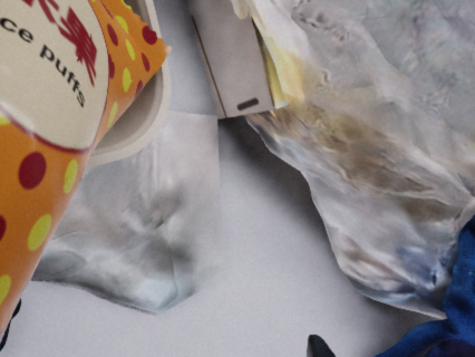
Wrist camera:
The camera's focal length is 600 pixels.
### Should the end effector go left or right so it's aligned with the small box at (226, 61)?
right

### Check whether pixel (294, 298) lies right of the TCP. Write 1 for yes and 0 for no.
1

### does the gripper need to shift left to line up with pixel (8, 231)
Write 1 for yes and 0 for no.
1

### Measured only along the gripper's pointing direction, how far away from the fingertips is the small box (cm)?
26.6 centimeters

### Pixel (294, 298): still ahead of the fingertips after they advance 50 centimeters in the direction they face? Write 1 for yes and 0 for no.
0

